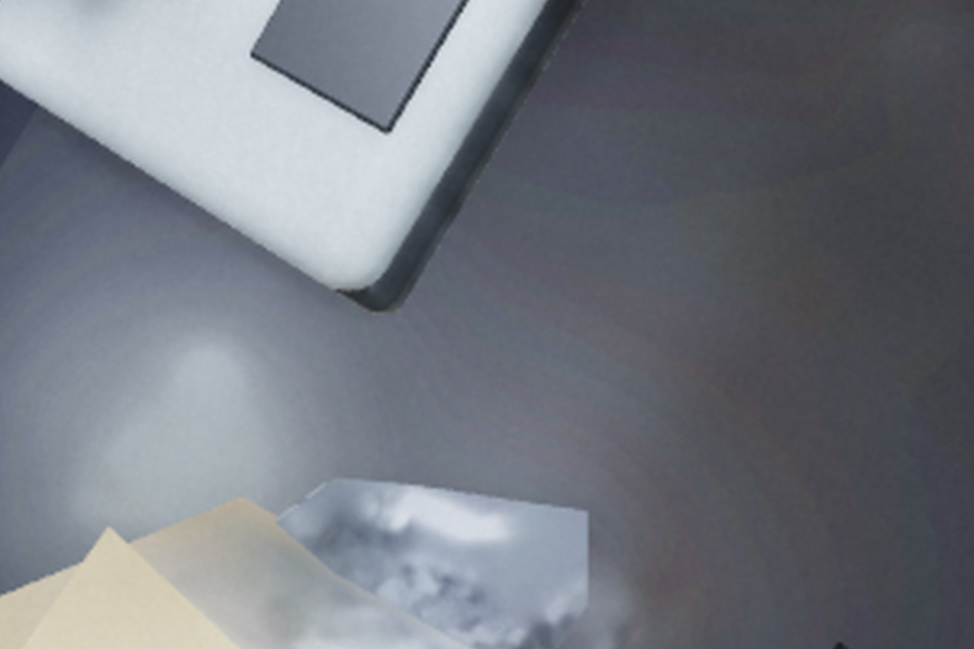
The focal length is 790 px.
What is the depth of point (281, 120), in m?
0.683
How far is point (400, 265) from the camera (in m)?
0.747
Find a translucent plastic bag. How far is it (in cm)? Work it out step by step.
Position in the image: (409, 551)
Edges: (312, 553), (588, 594)
Size in the image = sqrt((588 - 312)^2 + (594 - 553)^2) = 279 px
Real size: about 26.8 cm
Depth = focal length * real size / size in the image = 790 * 26.8 / 279 = 75.9 cm
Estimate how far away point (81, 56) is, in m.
0.730
